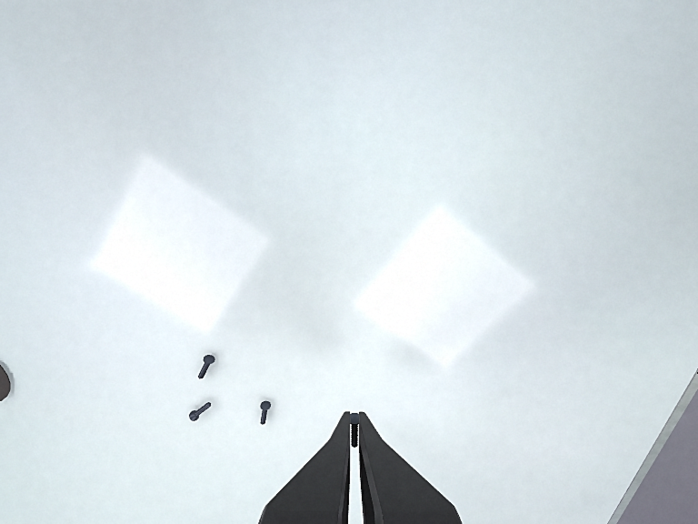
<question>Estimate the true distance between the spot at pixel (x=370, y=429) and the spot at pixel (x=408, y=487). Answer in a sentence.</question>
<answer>The real-world distance between the spot at pixel (x=370, y=429) and the spot at pixel (x=408, y=487) is approximately 4.1 cm.</answer>
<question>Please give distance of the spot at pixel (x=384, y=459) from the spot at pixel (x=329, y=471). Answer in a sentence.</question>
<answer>The real-world distance between the spot at pixel (x=384, y=459) and the spot at pixel (x=329, y=471) is approximately 2.0 cm.</answer>
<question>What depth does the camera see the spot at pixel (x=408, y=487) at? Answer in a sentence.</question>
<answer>The spot at pixel (x=408, y=487) is at a depth of 7.5 cm.</answer>
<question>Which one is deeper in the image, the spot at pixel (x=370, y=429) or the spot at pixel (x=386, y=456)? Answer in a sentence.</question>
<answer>Measured from the camera, the farther of the spot at pixel (x=386, y=456) and the spot at pixel (x=370, y=429) is the spot at pixel (x=370, y=429).</answer>
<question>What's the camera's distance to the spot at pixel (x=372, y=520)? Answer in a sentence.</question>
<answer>The camera sees the spot at pixel (x=372, y=520) at a depth of 10.3 cm.</answer>
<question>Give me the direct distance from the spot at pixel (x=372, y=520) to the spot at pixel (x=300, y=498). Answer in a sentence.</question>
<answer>The Euclidean distance from the spot at pixel (x=372, y=520) to the spot at pixel (x=300, y=498) measures 5.5 cm.</answer>
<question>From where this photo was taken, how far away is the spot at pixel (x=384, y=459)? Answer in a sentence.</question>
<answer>The spot at pixel (x=384, y=459) sits 9.0 cm from the camera.</answer>
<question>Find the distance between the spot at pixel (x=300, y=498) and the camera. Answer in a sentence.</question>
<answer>The spot at pixel (x=300, y=498) sits 7.0 cm from the camera.</answer>
